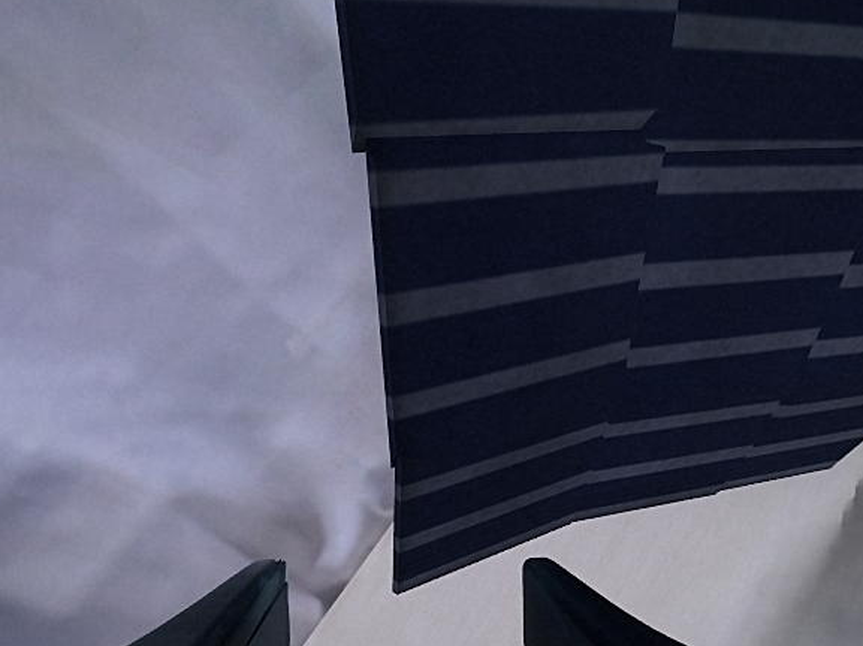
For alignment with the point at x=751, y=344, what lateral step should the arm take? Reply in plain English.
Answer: Roughly 4.5 inches to the right for the point at x=751, y=344.
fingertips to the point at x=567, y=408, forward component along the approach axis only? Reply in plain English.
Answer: 0.7 inches more.
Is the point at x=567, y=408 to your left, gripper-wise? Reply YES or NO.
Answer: NO
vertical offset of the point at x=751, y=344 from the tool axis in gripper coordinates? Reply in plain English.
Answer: For the arm to point straight at the point at x=751, y=344, its up/down shift in the end effector's frame is 2.4 inches up.
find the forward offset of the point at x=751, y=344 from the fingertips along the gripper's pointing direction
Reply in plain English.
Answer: About 1.0 inches, forward only.
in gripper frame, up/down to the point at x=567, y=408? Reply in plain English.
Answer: Jog 1.7 inches up.
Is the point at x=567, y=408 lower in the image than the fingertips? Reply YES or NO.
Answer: NO.
